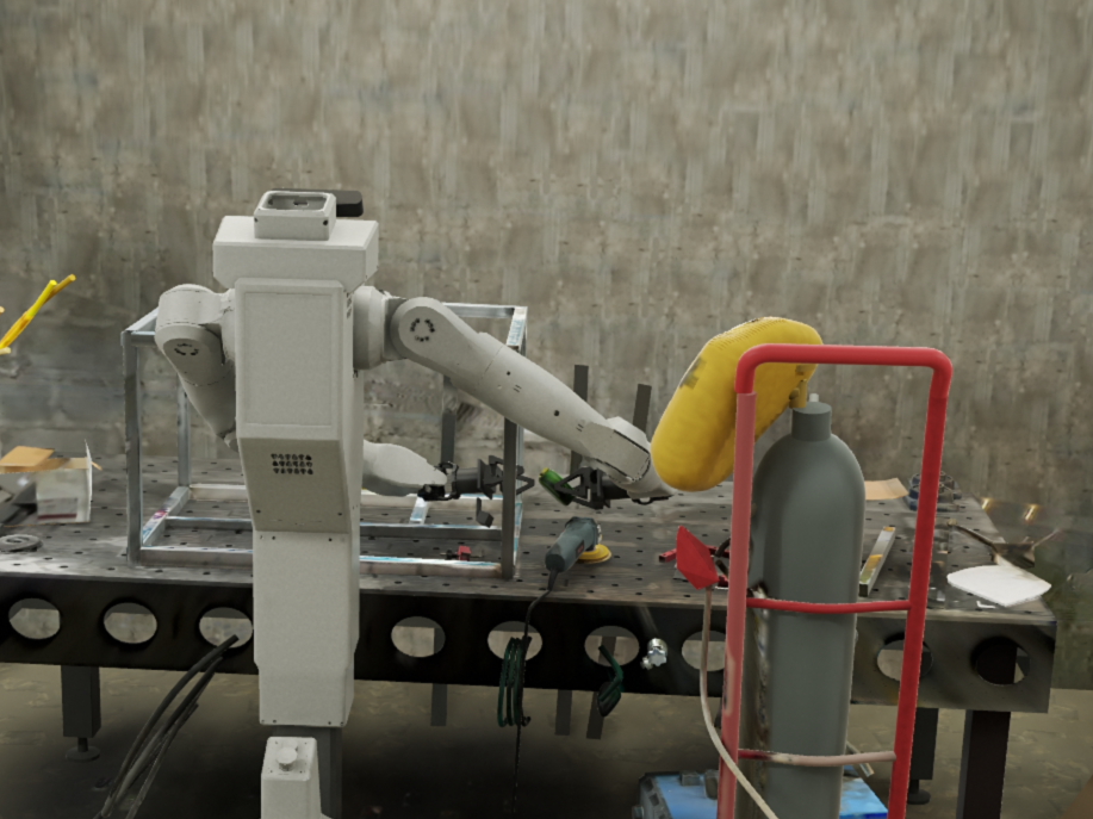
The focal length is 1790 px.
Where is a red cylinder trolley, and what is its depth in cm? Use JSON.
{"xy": [942, 385], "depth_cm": 299.8}
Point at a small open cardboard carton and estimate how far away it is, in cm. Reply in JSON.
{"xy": [30, 485], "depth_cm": 400.5}
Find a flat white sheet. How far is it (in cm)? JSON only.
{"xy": [1005, 587], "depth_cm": 382.6}
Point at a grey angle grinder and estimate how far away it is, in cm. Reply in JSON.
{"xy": [588, 548], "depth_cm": 388.0}
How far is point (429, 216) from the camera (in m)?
5.260
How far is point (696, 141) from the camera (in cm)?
516.7
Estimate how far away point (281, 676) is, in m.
3.409
